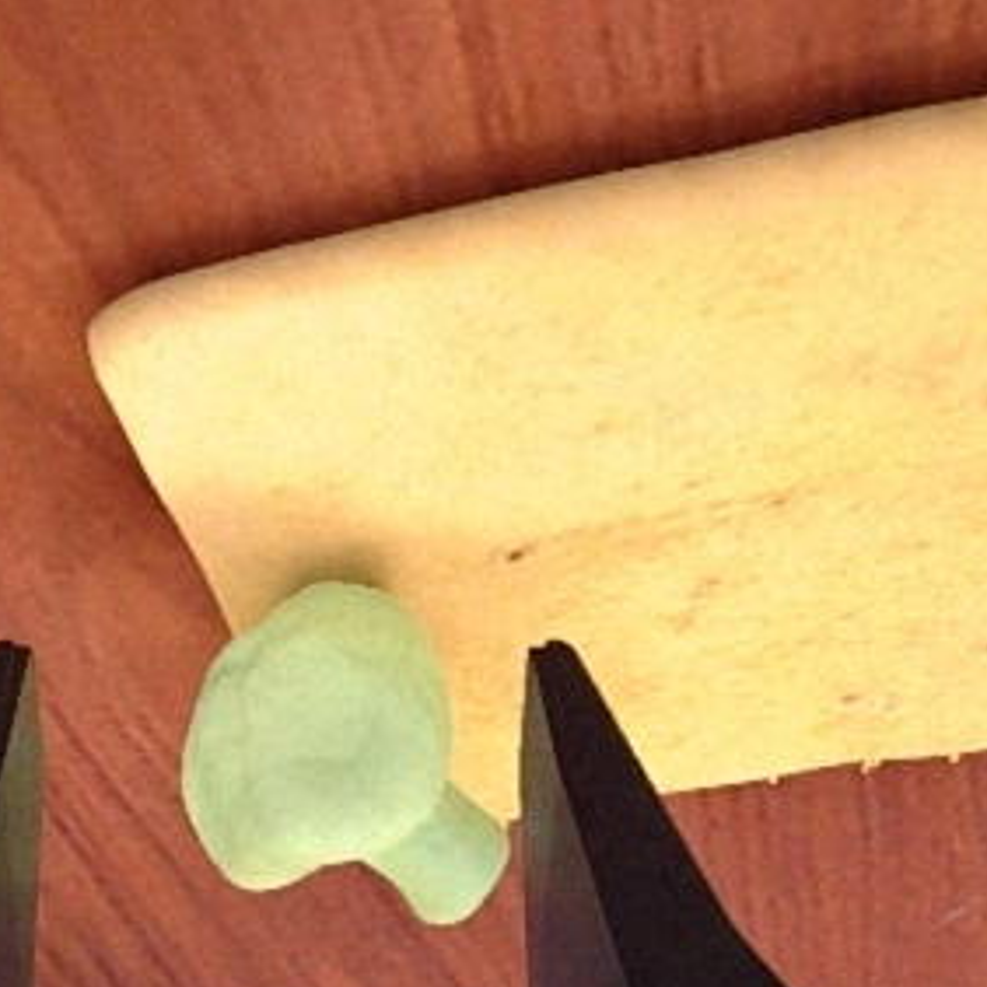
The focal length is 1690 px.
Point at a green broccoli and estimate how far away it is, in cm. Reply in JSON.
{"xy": [365, 729], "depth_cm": 17.1}
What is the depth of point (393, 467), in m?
0.18
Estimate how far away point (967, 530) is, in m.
0.19
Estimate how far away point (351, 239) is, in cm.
16.4
